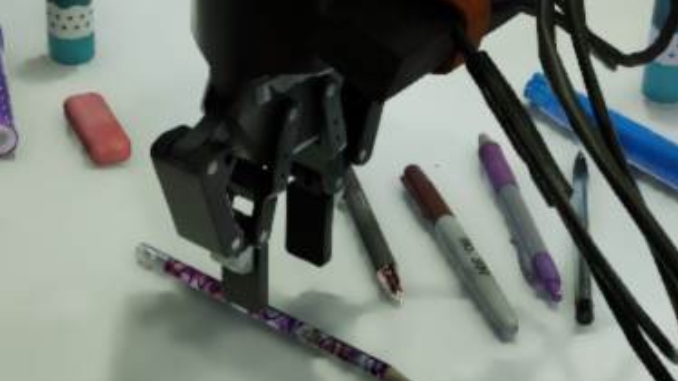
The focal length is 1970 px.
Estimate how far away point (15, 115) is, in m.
1.046
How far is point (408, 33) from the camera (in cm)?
71.8
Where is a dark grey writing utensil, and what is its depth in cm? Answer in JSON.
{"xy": [374, 231], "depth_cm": 95.4}
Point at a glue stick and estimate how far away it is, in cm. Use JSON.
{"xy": [67, 4], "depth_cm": 106.7}
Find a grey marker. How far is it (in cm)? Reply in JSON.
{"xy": [495, 298], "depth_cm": 91.3}
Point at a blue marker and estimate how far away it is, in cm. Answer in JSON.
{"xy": [651, 158], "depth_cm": 101.4}
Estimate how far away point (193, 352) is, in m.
0.888
